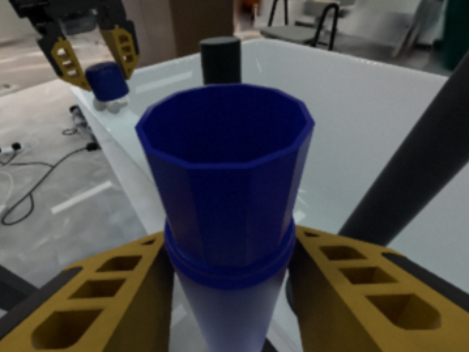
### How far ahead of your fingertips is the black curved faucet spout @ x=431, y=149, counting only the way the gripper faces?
0.016 meters

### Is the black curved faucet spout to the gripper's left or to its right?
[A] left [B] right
[B] right

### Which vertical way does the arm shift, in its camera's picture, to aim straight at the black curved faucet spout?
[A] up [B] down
[A] up

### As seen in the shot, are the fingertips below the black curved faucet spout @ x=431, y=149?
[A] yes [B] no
[A] yes

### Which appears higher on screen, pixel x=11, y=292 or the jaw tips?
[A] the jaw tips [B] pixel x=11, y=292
[A] the jaw tips

